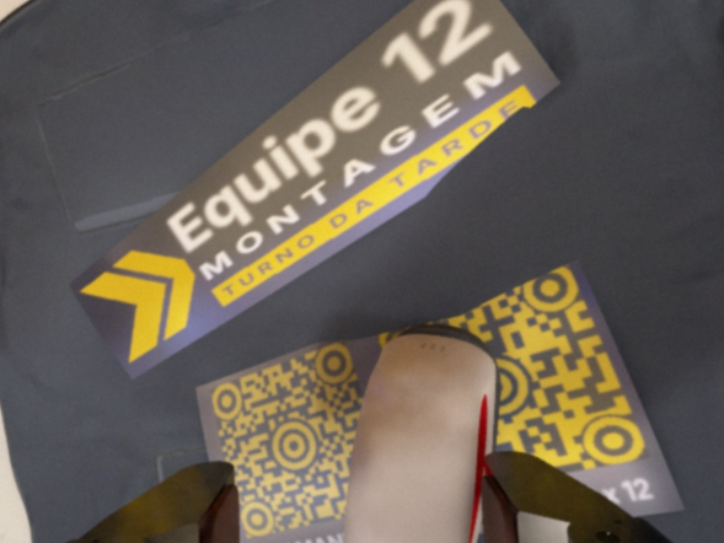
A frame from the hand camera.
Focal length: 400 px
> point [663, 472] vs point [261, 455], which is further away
point [261, 455]
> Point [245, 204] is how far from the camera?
23.3 cm
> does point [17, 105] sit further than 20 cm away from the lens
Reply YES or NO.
YES
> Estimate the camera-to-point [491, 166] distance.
19.3 cm
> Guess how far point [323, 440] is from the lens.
22.1 cm
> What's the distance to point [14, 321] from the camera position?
30.1 cm
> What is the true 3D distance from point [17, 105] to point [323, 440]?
32.1 cm
